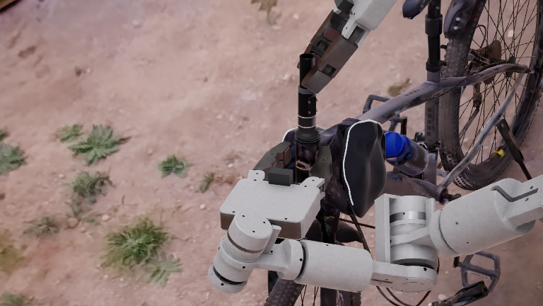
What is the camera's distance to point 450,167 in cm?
316.8

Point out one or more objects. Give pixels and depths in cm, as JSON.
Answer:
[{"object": "bottle", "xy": [417, 158], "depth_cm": 288.6}, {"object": "dark tapered cylinder", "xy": [312, 131], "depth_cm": 248.1}]

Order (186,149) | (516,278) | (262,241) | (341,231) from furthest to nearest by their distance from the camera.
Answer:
(186,149)
(516,278)
(341,231)
(262,241)

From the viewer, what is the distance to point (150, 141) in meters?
3.94

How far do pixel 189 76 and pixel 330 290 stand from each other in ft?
5.38

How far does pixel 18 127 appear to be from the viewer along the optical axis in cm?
415.9

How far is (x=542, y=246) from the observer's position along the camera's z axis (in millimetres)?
3277

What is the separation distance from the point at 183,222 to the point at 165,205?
0.311 feet

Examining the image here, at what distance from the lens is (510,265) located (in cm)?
325.9

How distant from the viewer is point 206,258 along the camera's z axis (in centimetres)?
355.1

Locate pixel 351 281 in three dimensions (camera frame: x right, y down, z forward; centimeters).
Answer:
(13.1, 21.1, 214.9)

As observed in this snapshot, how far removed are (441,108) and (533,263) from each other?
0.49 meters

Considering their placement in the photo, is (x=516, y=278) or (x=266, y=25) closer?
(x=516, y=278)

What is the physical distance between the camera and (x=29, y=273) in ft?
12.06

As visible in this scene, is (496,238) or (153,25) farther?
(153,25)

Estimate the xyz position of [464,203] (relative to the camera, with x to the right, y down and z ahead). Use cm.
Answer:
(31.0, 8.1, 209.6)

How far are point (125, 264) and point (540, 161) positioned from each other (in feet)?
3.81

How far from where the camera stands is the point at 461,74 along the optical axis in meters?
3.03
